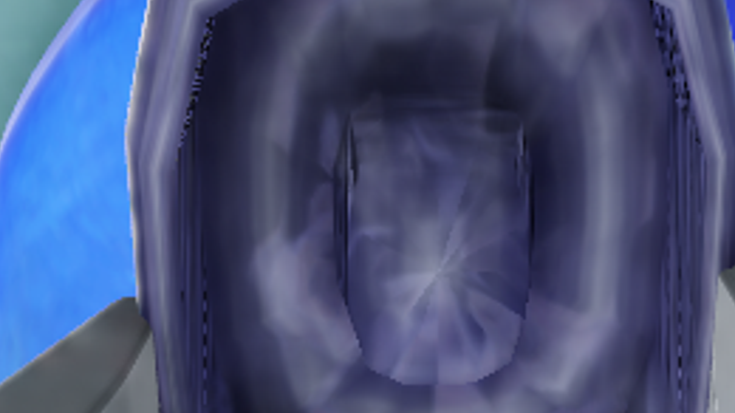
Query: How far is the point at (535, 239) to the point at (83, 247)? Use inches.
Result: Estimated: 3.7 in.
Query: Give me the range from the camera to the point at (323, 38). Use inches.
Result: Its depth is about 4.6 in.
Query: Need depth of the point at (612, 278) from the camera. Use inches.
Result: The point at (612, 278) sits about 4.9 in away.
